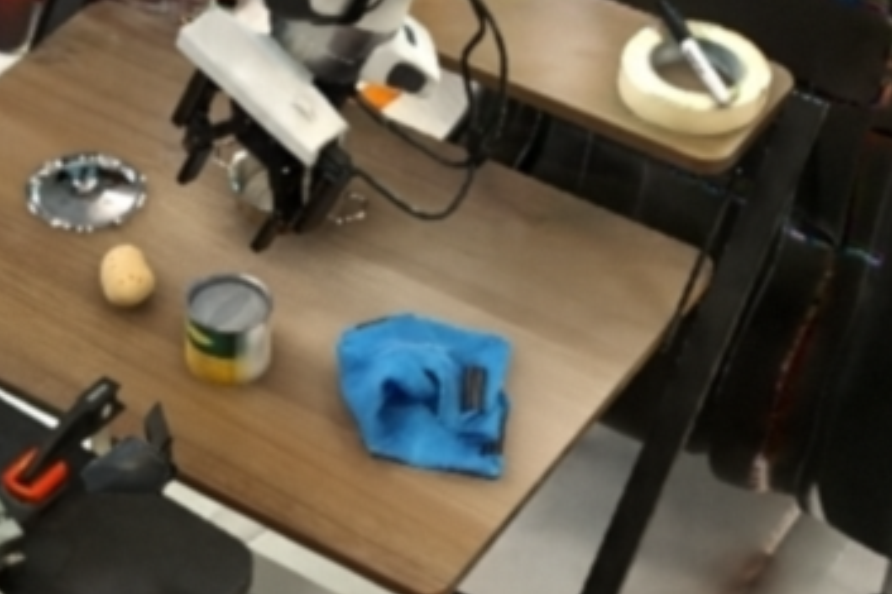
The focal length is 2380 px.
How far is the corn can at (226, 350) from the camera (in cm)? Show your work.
Real span ≈ 6.3 cm
Edges: (186, 350), (270, 350)
Apparent span = 270 − 186 = 84 px
Depth = focal length × real span ÷ apparent span = 2380 × 6.3 ÷ 84 = 178.5 cm
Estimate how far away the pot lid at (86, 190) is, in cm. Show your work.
Real span ≈ 9.9 cm
Edges: (25, 190), (145, 190)
Apparent span = 145 − 25 = 120 px
Depth = focal length × real span ÷ apparent span = 2380 × 9.9 ÷ 120 = 196.3 cm
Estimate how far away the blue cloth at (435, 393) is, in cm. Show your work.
Real span ≈ 12.8 cm
Edges: (341, 378), (510, 406)
Apparent span = √((510 − 341)² + (406 − 378)²) = 171 px
Depth = focal length × real span ÷ apparent span = 2380 × 12.8 ÷ 171 = 178.2 cm
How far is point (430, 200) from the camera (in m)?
1.97
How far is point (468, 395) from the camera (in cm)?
177.6
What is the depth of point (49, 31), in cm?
216.1
